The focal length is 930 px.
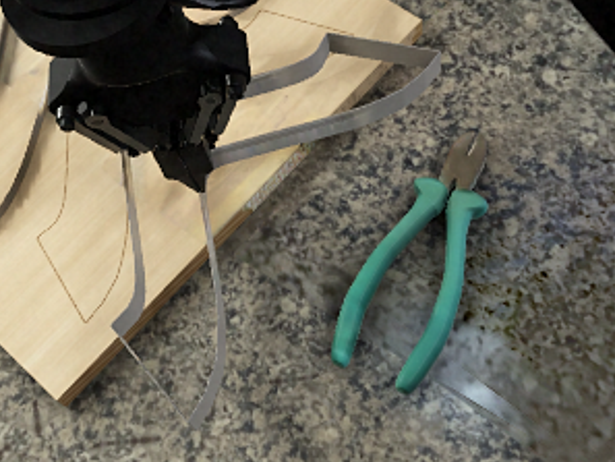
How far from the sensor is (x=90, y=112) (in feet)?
1.354

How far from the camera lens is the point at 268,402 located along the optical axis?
20.74 inches

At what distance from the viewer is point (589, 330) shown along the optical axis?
52.3 cm

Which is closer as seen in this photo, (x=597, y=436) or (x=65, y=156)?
(x=597, y=436)

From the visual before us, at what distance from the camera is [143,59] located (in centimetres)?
37.6

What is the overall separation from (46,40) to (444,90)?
326 millimetres

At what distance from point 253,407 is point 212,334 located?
0.051 meters

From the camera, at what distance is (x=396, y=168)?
581mm

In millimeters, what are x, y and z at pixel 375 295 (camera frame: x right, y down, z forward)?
(40, 37, 547)

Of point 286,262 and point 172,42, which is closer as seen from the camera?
point 172,42

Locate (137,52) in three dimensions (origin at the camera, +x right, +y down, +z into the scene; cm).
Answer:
(-6.8, -7.1, 37.1)

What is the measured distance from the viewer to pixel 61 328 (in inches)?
21.42

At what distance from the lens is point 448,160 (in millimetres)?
562

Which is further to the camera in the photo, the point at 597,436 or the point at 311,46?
the point at 311,46

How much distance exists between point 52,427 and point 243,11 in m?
0.295

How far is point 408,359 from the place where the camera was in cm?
51.0

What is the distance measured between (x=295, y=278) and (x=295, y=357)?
0.049m
